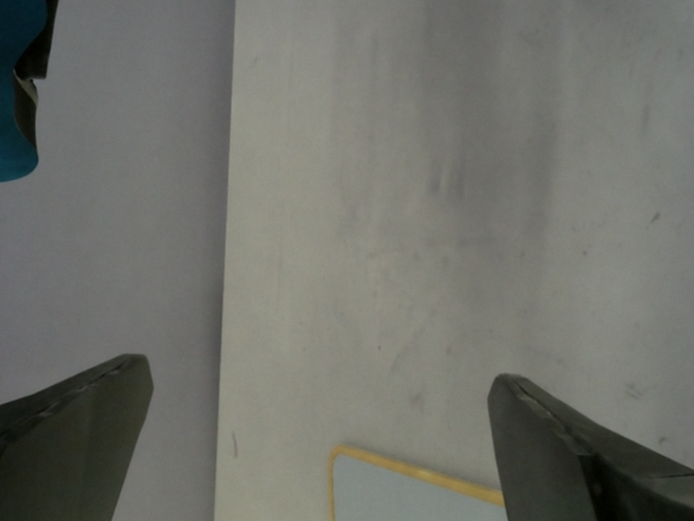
Q1. Let me know the depth of the spot at (578, 1). I need it in meters. Tell me briefly.
A1. Approximately 0.269 metres.

Q2. What's the z-distance of the spot at (265, 464) from the camera (meters)? Tell me briefly.
A2. It's roughly 0.571 metres from the lens.

Q3. The spot at (585, 129) vs the spot at (297, 241): is the first one nearer the camera? (Y/N)
A3. Y

Q4. Which one's nearer, the spot at (692, 163) or the spot at (354, 454)? Tell me briefly.
A4. It's the spot at (692, 163).

Q5. how far apart the spot at (297, 241) and the spot at (578, 1)
I need it in meters. Tell me briefly.
A5. About 0.296 metres.

Q6. dist the spot at (354, 454) to the spot at (585, 129) (meters)? Tell me briefly.
A6. About 0.254 metres apart.

